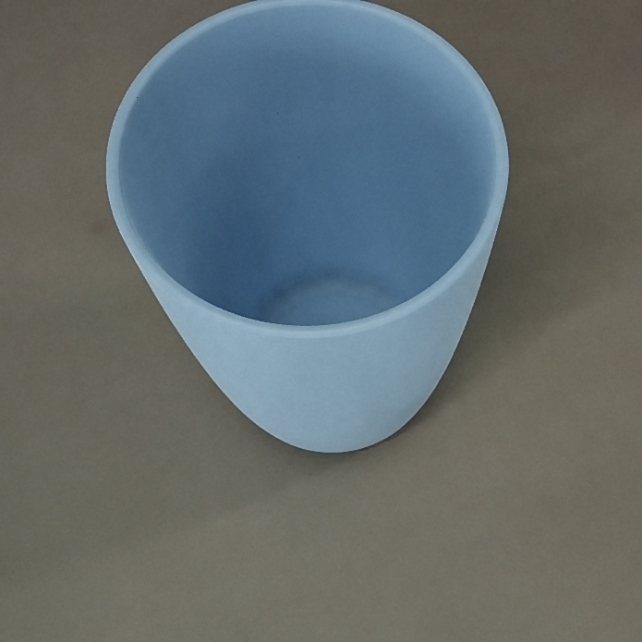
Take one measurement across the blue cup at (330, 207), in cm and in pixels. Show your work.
Physical size ≈ 9.0 cm
Opposite edges: (205, 19), (442, 374)
Apparent size = sqrt((442 - 205)^2 + (374 - 19)^2) = 427 px
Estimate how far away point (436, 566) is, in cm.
32.0
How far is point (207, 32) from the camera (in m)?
0.248
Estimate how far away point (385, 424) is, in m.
0.297
